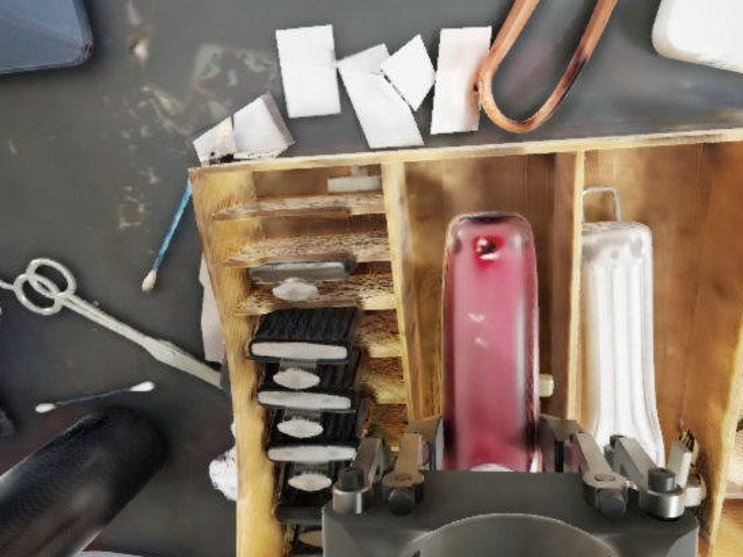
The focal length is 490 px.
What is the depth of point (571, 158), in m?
0.205
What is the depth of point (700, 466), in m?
0.271
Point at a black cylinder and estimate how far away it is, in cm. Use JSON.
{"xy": [86, 488], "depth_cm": 26.3}
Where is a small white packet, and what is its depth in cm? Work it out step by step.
Pixel: (254, 135)
Edge pixels: (235, 143), (283, 118)
Span in pixels = √((283 − 235)² + (143 − 118)²) = 54 px
Actual span ≈ 2.9 cm
Depth = focal length × actual span / span in pixels = 490 × 2.9 / 54 = 26.3 cm
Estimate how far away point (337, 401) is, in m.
0.233
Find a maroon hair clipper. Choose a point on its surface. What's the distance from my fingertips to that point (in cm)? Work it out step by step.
Where the fingertips would meet: pixel (489, 419), depth ≈ 23.7 cm
Maroon hair clipper: pixel (477, 249), depth ≈ 19.2 cm
Ahead = object depth − fingertip depth = 19.2 − 23.7 = -4.5 cm
Right of the fingertips ≈ -0.9 cm
Down from the fingertips ≈ -7.6 cm
Distance = √(ahead² + right² + down²) = √((-4.5)² + (-0.9)² + (-7.6)²) = 8.9 cm
